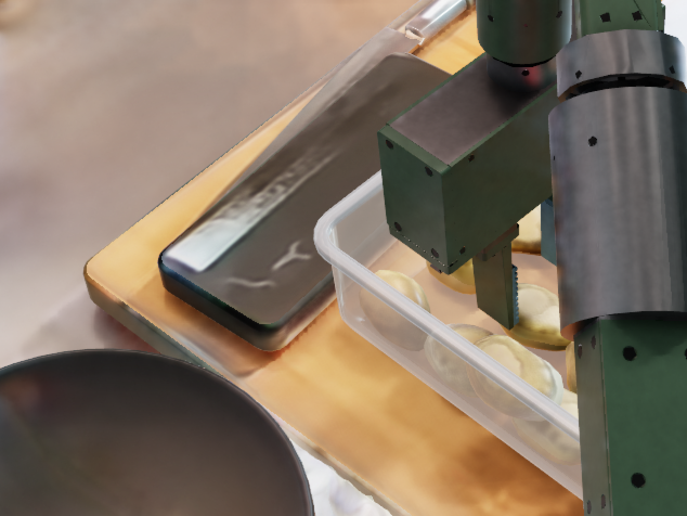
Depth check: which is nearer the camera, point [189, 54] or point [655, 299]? Point [655, 299]
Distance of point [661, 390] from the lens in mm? 636 mm
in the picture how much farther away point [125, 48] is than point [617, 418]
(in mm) 582 mm
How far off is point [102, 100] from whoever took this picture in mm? 1178 mm
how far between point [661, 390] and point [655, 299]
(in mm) 33 mm
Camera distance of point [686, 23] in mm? 1115 mm
